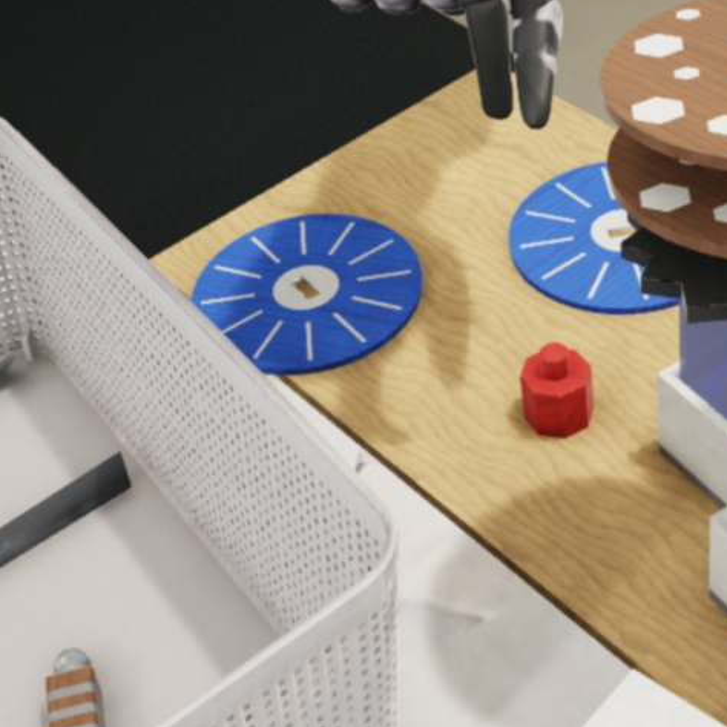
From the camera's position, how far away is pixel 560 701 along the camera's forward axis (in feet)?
1.89

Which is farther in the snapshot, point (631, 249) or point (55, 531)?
point (55, 531)

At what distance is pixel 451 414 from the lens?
687 millimetres

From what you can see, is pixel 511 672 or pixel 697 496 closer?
pixel 511 672

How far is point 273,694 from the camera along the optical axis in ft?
1.51

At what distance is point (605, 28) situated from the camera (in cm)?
225.7

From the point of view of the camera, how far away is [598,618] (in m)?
0.60

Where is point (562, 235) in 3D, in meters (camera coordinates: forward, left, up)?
(0.757, -0.096, 0.062)

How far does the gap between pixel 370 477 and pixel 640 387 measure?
12.4 centimetres

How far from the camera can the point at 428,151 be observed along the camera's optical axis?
82.8cm

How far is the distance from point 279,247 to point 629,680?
0.36 m

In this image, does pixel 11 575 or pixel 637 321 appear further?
pixel 637 321

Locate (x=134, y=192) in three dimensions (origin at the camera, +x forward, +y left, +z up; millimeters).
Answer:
(2113, 307, 229)

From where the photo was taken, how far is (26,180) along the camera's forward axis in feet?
2.19

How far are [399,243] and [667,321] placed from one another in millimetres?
141

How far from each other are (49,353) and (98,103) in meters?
1.60

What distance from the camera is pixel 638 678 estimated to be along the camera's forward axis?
18.97 inches
